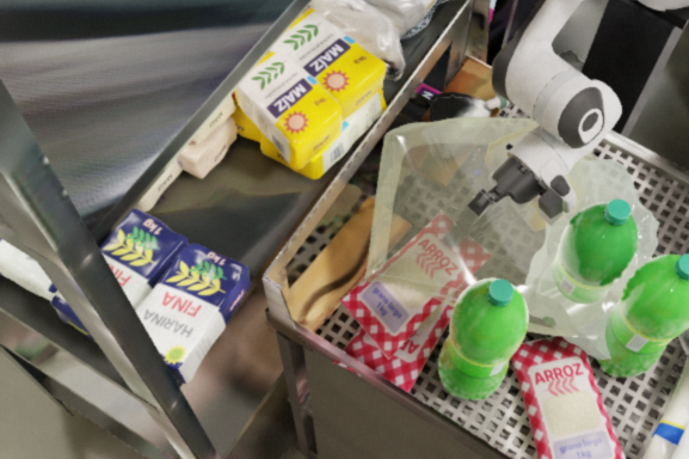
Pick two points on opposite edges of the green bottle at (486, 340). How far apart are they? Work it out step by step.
Physical size ≈ 9.4 cm
Endpoints: (449, 328), (516, 350)
Size in pixels = √((516 − 449)² + (350 − 328)²) = 71 px
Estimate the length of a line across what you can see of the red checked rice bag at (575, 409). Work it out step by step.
Physical size ≈ 11.9 cm
Endpoints: (529, 422), (603, 402)
Size in pixels = √((603 − 529)² + (422 − 402)²) = 77 px
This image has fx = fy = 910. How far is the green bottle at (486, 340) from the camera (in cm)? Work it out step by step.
Depth = focal length × physical size / size in pixels = 910 × 9.4 / 71 = 120.5 cm
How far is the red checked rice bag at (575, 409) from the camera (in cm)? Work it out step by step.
Depth = focal length × physical size / size in pixels = 910 × 11.9 / 77 = 140.6 cm
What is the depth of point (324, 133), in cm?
129.0
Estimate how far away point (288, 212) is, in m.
1.368
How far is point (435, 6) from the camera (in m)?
1.555
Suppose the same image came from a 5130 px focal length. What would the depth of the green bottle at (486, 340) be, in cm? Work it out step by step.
Depth = focal length × physical size / size in pixels = 5130 × 9.4 / 71 = 679.2 cm
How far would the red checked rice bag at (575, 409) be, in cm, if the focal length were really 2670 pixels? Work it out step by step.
Depth = focal length × physical size / size in pixels = 2670 × 11.9 / 77 = 412.6 cm
